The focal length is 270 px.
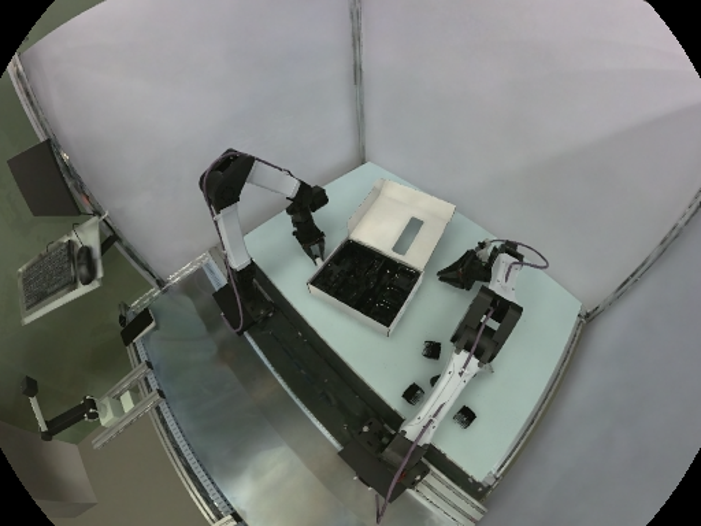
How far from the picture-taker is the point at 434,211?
0.869 m

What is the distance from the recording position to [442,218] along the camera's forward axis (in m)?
0.858

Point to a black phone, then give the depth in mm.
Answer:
(136, 328), 706 mm

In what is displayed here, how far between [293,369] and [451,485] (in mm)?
512

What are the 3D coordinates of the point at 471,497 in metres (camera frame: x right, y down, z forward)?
(0.295, 0.571, 0.442)

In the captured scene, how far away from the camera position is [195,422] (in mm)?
582

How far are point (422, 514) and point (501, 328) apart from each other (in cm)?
48.9

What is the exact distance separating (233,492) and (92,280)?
64.6cm

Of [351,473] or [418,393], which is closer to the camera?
[351,473]

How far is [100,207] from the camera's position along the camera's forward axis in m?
0.541

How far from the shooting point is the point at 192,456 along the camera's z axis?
499 mm

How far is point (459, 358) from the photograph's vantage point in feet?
1.454

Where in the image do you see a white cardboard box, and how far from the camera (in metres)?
(412,237), 0.839 metres

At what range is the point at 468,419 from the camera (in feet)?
1.839

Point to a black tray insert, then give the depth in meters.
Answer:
(385,304), 0.741 meters

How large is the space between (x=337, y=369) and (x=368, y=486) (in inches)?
12.87

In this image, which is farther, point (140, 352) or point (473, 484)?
point (140, 352)

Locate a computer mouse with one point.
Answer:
(86,266)

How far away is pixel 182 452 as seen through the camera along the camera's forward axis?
1.716ft

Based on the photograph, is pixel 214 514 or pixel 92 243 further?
pixel 92 243

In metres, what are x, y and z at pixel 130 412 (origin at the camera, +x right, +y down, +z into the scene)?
(-0.635, 0.433, 0.521)
